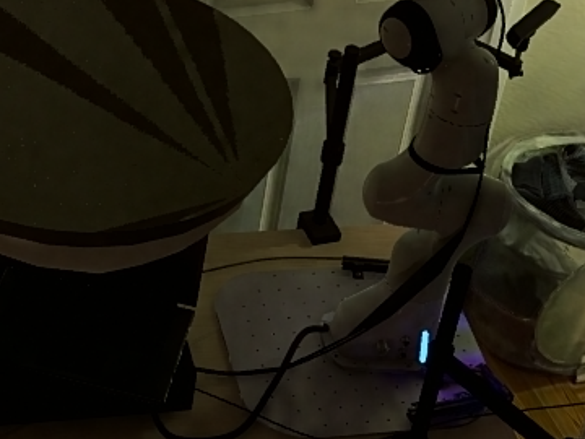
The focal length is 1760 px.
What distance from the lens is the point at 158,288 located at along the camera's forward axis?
3049 millimetres

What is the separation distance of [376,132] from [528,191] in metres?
0.479

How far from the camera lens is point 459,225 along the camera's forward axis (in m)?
2.968

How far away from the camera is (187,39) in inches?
52.47

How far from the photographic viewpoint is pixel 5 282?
304.3cm

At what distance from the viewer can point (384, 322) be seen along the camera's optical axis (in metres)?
3.107

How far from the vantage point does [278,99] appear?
4.113 ft

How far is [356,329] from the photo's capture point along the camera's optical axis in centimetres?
303.4

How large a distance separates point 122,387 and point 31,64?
165.5cm

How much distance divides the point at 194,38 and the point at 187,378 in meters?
1.675

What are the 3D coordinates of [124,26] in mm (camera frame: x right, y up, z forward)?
(-127, 146, 1334)

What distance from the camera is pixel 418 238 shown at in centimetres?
305.9

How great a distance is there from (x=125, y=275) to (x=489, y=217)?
63.5 centimetres

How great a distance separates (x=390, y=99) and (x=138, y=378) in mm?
1486

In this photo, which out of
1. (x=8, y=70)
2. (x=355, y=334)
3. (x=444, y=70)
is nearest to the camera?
(x=8, y=70)

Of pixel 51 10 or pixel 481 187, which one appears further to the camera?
pixel 481 187

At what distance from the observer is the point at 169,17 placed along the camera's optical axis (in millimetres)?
1313

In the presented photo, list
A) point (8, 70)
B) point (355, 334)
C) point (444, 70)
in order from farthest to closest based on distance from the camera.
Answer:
point (355, 334)
point (444, 70)
point (8, 70)

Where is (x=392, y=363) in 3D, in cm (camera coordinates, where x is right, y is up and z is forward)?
(17.9, -25.8, 314.7)

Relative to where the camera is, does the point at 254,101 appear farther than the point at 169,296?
No

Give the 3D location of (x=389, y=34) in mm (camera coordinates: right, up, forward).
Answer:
(153, 291, 2786)

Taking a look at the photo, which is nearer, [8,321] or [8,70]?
[8,70]

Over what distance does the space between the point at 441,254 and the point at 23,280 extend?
725mm
